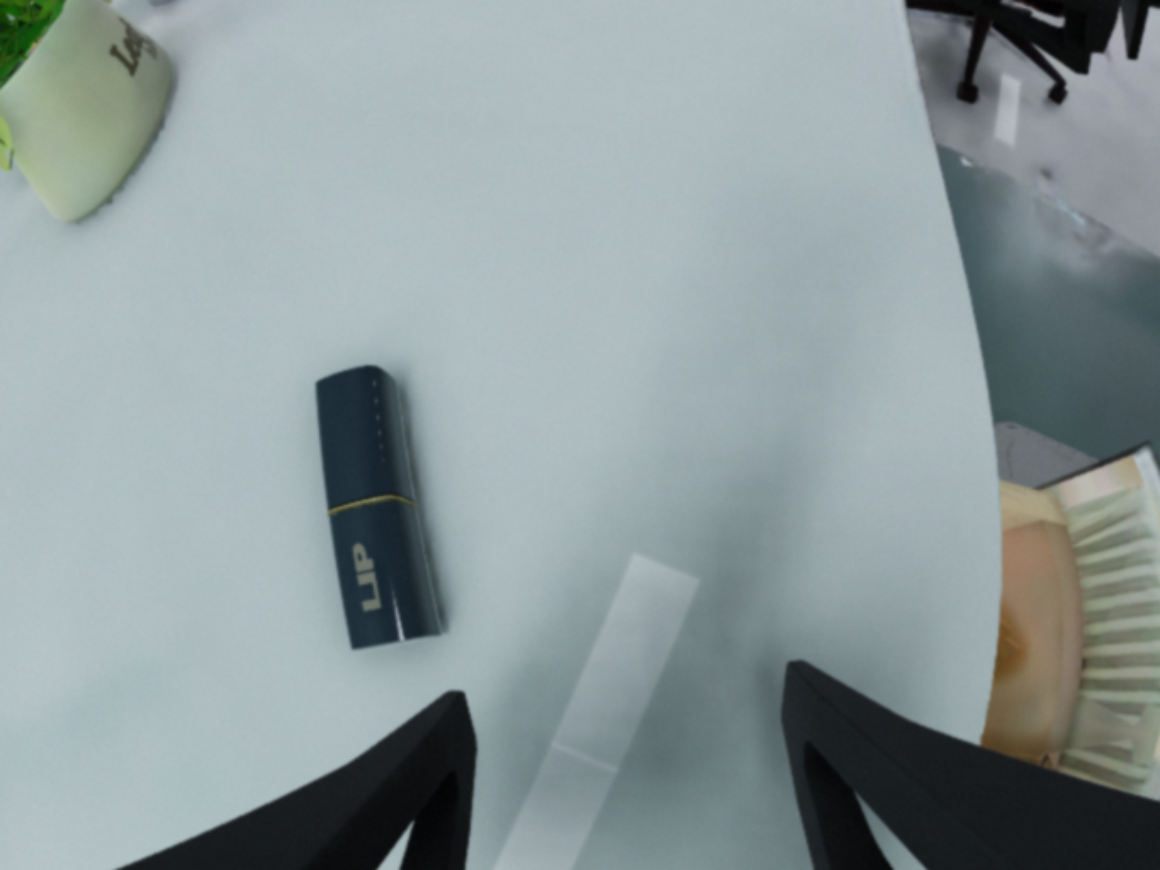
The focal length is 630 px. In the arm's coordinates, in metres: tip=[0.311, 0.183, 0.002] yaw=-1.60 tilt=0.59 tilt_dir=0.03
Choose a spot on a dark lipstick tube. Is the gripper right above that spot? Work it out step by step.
Dark lipstick tube: at (372, 520)
Where the gripper would land: (635, 679)
Offset right in the picture: about -0.060 m
Offset up in the picture: about 0.040 m
Picture right, in the arm's axes = (cos(yaw), sin(yaw)) = (cos(-1.60), sin(-1.60)) = (-0.029, -1.000)
Picture up, in the arm's axes = (-sin(yaw), cos(yaw)) = (1.000, -0.029)
Move = offset right * picture right + offset up * picture up = -0.060 * (-0.029, -1.000) + 0.040 * (1.000, -0.029) = (0.042, 0.059) m
Goal = tip + move = (0.311, 0.183) + (0.042, 0.059) = (0.353, 0.242) m
Distance to move = sqrt(0.042^2 + 0.059^2) = 0.072 m
Lined up (within 0.02 m)? 0.072 >= 0.02, so no
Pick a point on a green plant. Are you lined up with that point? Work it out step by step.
Green plant: at (67, 121)
Where the gripper would land: (635, 679)
Offset right in the picture: about -0.230 m
Offset up in the picture: about 0.202 m
Picture right, in the arm's axes = (cos(yaw), sin(yaw)) = (cos(-1.60), sin(-1.60)) = (-0.029, -1.000)
Picture up, in the arm's axes = (-sin(yaw), cos(yaw)) = (1.000, -0.029)
Move = offset right * picture right + offset up * picture up = -0.230 * (-0.029, -1.000) + 0.202 * (1.000, -0.029) = (0.209, 0.224) m
Goal = tip + move = (0.311, 0.183) + (0.209, 0.224) = (0.520, 0.407) m
Distance to move = sqrt(0.209^2 + 0.224^2) = 0.306 m
Lined up (within 0.02 m)? 0.306 >= 0.02, so no
